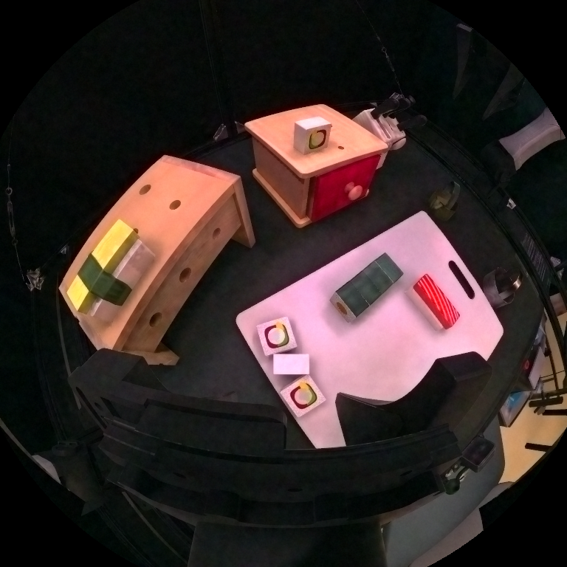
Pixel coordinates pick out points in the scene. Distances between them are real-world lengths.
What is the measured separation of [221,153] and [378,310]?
0.415 meters

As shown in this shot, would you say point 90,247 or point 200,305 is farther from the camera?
point 200,305

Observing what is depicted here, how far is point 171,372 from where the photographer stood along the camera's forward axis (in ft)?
0.807

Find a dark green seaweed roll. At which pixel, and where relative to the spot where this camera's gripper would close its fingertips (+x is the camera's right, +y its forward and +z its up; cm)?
(390,269), offset (12.6, 9.7, 10.1)

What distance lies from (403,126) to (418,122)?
1.14 inches

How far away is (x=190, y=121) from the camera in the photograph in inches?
12.43

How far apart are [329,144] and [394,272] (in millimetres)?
178

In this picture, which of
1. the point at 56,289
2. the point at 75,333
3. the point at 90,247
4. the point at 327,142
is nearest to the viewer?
the point at 90,247

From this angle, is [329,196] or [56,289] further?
[56,289]

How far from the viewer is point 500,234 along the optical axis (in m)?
0.323

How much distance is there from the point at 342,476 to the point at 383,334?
26.1cm

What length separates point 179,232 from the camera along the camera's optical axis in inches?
6.66

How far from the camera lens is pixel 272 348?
0.230 meters

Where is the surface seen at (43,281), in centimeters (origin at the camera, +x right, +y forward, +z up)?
(-58.1, 29.8, 0.4)

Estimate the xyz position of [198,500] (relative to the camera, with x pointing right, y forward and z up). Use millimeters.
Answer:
(-17, 26, -44)

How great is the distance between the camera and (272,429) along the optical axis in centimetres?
3.4

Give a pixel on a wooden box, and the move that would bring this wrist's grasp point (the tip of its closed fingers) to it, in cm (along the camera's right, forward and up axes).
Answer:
[293,178], offset (1.0, 10.6, 21.6)

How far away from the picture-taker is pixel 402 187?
1.159 feet

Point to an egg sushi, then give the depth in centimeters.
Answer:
(121, 258), 13.4 centimeters

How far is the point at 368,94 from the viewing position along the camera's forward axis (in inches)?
17.74
